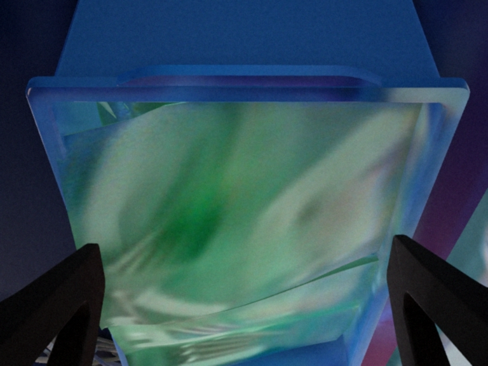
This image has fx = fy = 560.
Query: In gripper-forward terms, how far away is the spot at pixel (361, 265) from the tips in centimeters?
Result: 2.4
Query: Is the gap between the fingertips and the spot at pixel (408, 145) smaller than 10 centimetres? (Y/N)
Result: Y
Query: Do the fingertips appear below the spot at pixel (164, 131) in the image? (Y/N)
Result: Y
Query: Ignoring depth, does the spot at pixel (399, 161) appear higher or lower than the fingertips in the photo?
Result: higher
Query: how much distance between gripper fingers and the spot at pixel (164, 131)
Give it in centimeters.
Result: 3.8
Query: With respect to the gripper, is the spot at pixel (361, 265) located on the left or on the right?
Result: right
